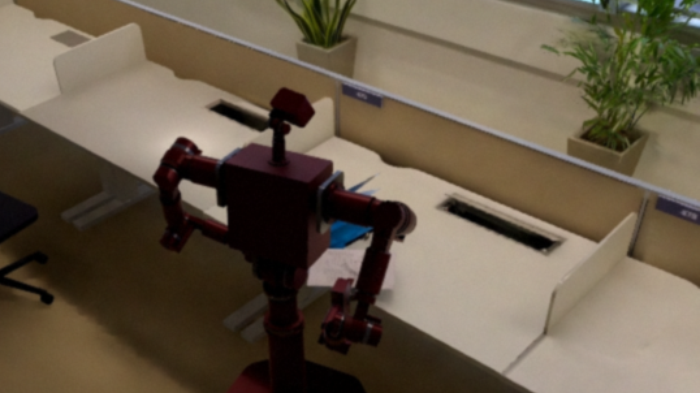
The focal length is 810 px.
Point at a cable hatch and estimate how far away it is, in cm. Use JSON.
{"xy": [547, 251], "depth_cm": 293.4}
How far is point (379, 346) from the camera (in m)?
3.677
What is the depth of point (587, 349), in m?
2.547
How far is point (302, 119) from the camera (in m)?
2.334
